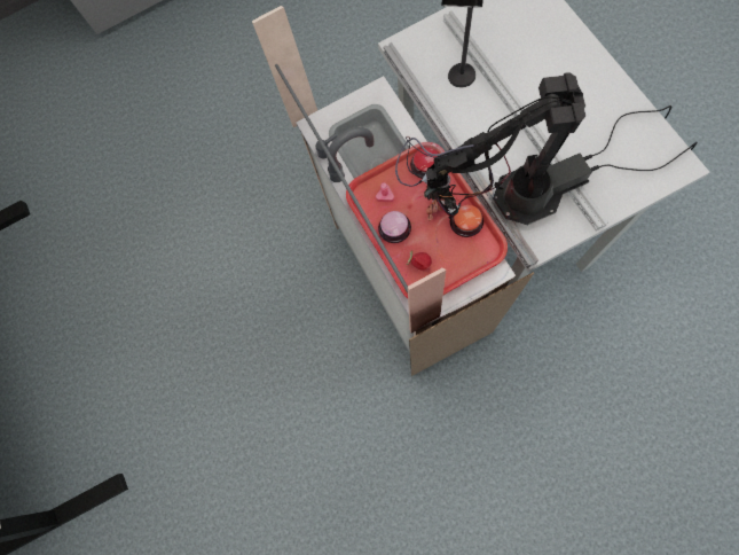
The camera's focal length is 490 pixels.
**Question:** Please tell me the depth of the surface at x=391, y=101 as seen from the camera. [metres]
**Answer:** 1.49

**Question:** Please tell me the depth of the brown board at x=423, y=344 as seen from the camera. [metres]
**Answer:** 1.43

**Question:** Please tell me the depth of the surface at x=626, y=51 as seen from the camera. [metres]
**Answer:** 2.34

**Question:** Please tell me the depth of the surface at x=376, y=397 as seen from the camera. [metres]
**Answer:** 1.94

